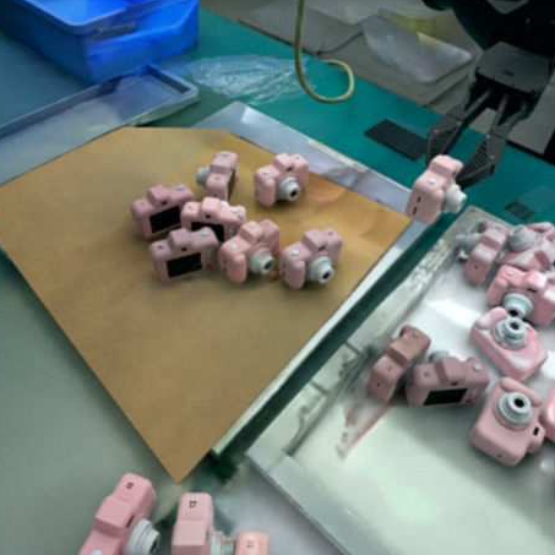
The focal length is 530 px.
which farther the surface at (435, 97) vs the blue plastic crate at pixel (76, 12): The surface at (435, 97)
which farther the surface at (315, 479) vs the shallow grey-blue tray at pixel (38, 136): The shallow grey-blue tray at pixel (38, 136)
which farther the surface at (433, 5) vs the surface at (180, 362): The surface at (433, 5)
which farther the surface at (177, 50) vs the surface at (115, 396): The surface at (177, 50)
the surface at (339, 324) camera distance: 642 mm
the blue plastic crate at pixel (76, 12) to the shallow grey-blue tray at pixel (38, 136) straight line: 460 mm
